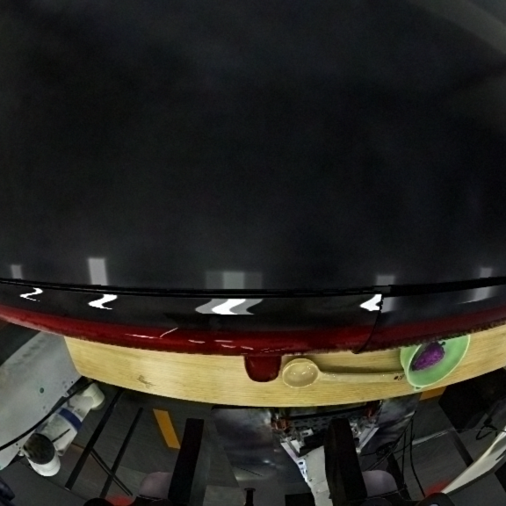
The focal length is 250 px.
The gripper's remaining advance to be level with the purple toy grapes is 238 millimeters.
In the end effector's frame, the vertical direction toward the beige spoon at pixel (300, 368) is down.
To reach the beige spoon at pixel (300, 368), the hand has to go right.
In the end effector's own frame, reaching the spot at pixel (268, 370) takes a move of 0 millimeters left, 32 millimeters up and 6 millimeters forward.
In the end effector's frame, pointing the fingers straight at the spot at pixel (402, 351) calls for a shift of 261 millimeters right and 199 millimeters down.
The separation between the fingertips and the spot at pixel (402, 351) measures 417 millimeters.
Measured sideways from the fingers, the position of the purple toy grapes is 322 millimeters right.
